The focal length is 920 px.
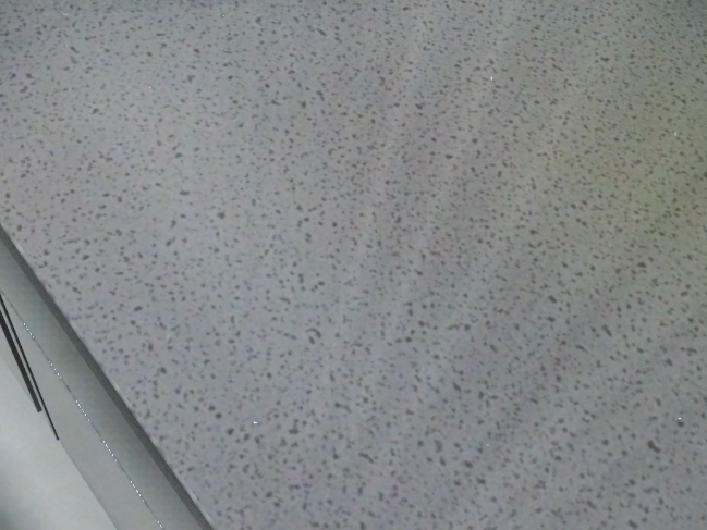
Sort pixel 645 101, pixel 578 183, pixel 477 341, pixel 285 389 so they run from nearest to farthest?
1. pixel 285 389
2. pixel 477 341
3. pixel 578 183
4. pixel 645 101

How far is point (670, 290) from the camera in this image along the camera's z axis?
0.428 meters

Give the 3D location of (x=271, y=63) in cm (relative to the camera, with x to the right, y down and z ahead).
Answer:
(-4.2, -10.1, 46.7)

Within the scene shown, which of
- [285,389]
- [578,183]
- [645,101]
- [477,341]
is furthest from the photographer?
[645,101]

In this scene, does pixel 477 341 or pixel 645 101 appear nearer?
pixel 477 341

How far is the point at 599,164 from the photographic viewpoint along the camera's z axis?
461mm

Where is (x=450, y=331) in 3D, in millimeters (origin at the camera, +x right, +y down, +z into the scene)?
(42, 29, 400)

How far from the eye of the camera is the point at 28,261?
0.390 meters

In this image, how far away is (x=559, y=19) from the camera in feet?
1.678

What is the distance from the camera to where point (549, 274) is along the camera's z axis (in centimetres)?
42.3

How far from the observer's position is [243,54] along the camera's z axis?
1.533 ft

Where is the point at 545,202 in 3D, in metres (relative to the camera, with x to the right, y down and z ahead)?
(0.091, -0.029, 0.444)

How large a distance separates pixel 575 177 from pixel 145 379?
22.9cm

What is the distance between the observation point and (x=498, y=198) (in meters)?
0.442

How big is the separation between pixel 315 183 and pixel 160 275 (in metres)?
0.087

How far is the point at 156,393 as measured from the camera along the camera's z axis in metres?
0.366

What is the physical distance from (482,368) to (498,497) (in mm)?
57

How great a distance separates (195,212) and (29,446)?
0.893 m

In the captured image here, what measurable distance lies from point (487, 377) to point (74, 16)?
0.899 ft

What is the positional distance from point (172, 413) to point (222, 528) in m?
0.051

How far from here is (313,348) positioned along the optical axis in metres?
0.387

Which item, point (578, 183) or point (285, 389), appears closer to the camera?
point (285, 389)
